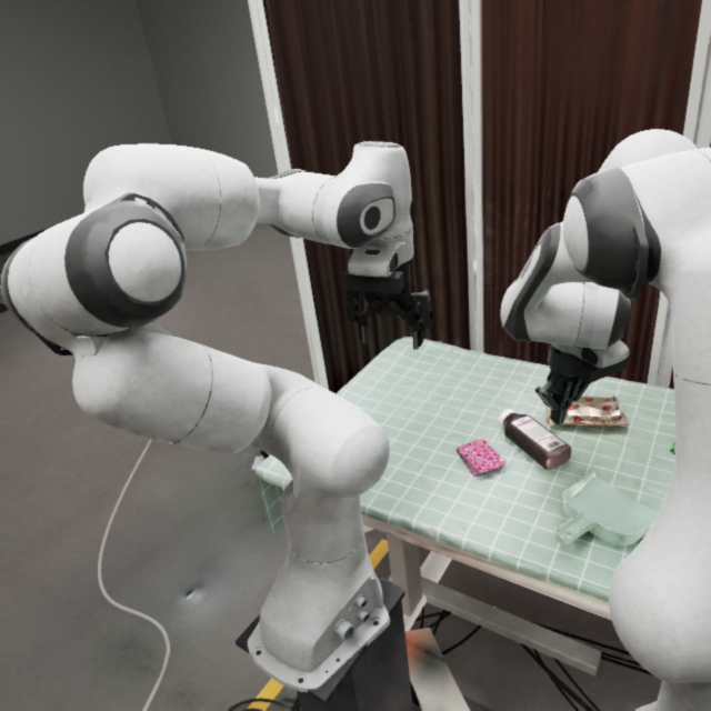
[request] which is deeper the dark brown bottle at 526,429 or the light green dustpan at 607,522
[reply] The dark brown bottle.
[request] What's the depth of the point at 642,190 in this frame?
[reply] 0.494 m.
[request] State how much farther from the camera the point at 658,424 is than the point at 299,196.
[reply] 0.379 m.
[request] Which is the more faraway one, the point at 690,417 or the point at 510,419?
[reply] The point at 510,419.
